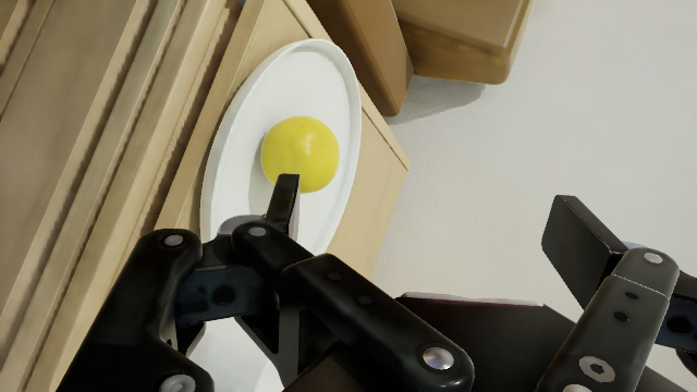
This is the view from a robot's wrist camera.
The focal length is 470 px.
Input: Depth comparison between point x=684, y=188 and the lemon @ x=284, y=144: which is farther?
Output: point x=684, y=188
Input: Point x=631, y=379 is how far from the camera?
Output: about 0.075 metres
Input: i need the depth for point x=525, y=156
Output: about 0.858 metres
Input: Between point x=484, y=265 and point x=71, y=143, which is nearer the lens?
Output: point x=71, y=143
